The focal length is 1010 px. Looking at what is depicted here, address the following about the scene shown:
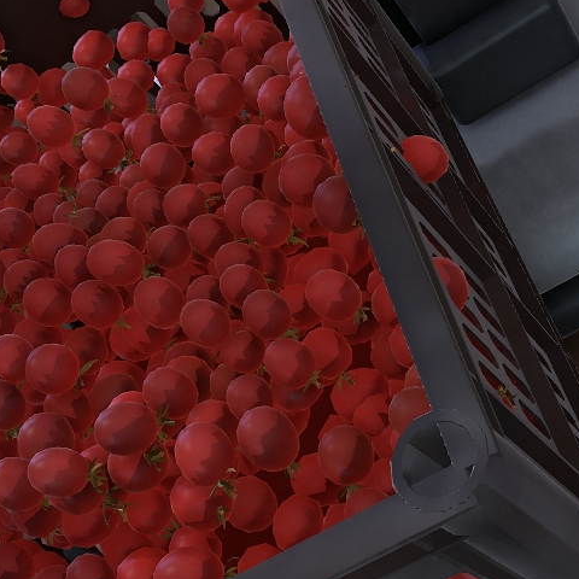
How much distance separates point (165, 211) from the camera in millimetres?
541

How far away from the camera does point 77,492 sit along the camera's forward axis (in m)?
0.45

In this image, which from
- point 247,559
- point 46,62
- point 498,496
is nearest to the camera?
point 498,496

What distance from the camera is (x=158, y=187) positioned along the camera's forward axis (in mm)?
567

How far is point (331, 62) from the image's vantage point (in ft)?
1.46

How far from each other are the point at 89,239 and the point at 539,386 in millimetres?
257

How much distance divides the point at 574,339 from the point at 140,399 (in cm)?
60.4

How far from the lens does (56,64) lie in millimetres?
716

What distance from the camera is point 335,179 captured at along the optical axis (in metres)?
0.47

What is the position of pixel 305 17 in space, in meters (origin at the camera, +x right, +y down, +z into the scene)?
(0.008, -0.126, 0.467)

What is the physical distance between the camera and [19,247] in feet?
2.02

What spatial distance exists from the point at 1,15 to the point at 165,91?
13.0 centimetres

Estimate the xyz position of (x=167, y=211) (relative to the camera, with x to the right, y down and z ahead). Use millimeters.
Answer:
(-65, -42, 540)

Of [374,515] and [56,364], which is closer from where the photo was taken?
[374,515]

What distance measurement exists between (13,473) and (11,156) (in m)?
0.29

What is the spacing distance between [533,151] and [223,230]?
0.44m

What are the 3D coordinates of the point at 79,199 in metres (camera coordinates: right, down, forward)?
(-0.129, -0.055, 0.624)

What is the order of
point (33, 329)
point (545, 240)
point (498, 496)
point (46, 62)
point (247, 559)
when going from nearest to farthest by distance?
1. point (498, 496)
2. point (247, 559)
3. point (33, 329)
4. point (46, 62)
5. point (545, 240)

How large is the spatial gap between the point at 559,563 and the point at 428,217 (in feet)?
0.62

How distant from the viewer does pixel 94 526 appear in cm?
51.6

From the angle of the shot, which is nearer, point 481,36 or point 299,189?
point 299,189

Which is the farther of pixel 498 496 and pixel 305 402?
pixel 305 402

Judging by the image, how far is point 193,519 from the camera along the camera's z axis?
454 millimetres
